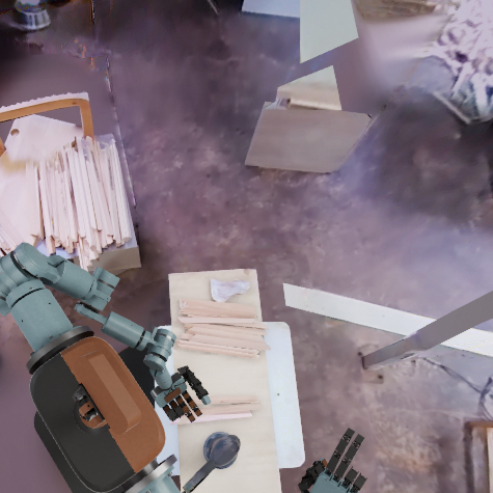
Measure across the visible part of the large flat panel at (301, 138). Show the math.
Physical size ≈ 46.4 cm
Edge pixels: (253, 133), (353, 145)
Apparent size = √((353 - 253)² + (145 - 133)²) = 101 px
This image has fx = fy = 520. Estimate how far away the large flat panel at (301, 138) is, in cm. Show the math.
Depth = focal length · physical size / apparent size = 520 · 46.4 / 101 = 238.9 cm
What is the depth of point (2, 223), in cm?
190.5
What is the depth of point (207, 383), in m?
1.840
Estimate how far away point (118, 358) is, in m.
1.116
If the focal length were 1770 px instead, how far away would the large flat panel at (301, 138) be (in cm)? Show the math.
Depth = focal length · physical size / apparent size = 1770 · 46.4 / 101 = 813.1 cm
